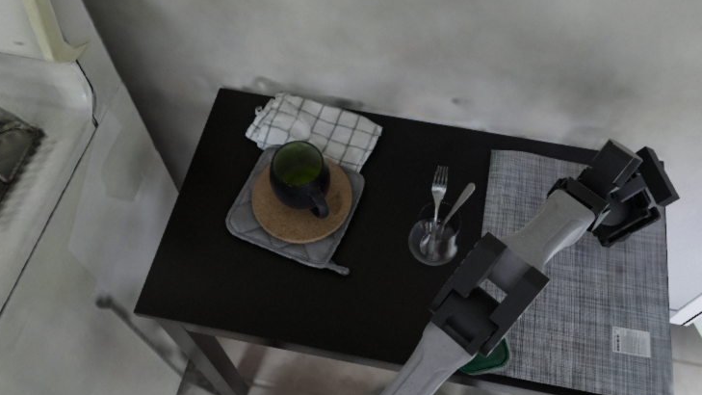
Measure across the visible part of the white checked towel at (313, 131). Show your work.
Actual size ≈ 23.0 cm
Endpoints: (257, 116), (374, 147)
Apparent size = √((374 - 257)² + (147 - 116)²) = 121 px
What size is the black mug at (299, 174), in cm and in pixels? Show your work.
Actual size ≈ 11.7 cm
Endpoints: (299, 140), (299, 210)
Apparent size = 210 - 140 = 70 px
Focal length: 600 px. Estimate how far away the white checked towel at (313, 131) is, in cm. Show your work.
Depth = focal length × actual size / apparent size = 600 × 23.0 / 121 = 114.0 cm
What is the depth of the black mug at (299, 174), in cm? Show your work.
Depth = focal length × actual size / apparent size = 600 × 11.7 / 70 = 100.3 cm
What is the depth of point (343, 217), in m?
1.073
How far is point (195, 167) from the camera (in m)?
1.138
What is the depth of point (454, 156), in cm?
115.8
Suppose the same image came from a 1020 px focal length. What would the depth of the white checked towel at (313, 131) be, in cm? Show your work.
Depth = focal length × actual size / apparent size = 1020 × 23.0 / 121 = 193.9 cm
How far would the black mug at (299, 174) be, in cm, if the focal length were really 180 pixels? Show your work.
Depth = focal length × actual size / apparent size = 180 × 11.7 / 70 = 30.1 cm
